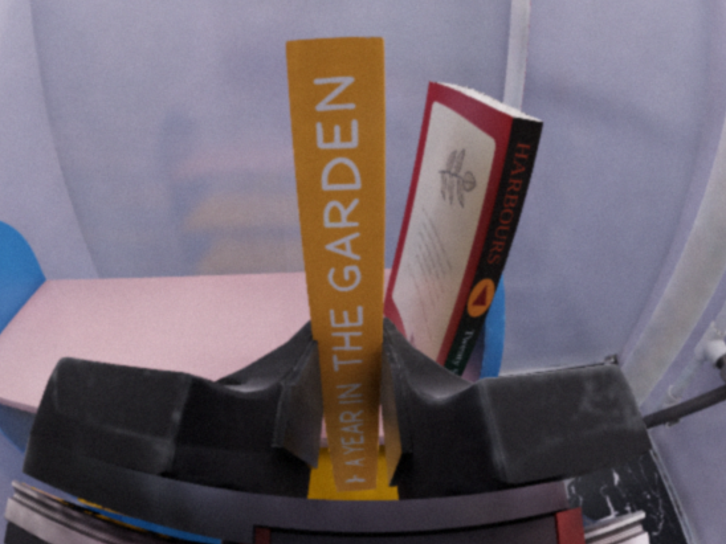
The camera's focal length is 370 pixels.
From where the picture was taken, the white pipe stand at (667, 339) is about 0.144 meters away.
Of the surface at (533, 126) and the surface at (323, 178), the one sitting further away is the surface at (533, 126).
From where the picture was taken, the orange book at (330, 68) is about 0.072 meters away.
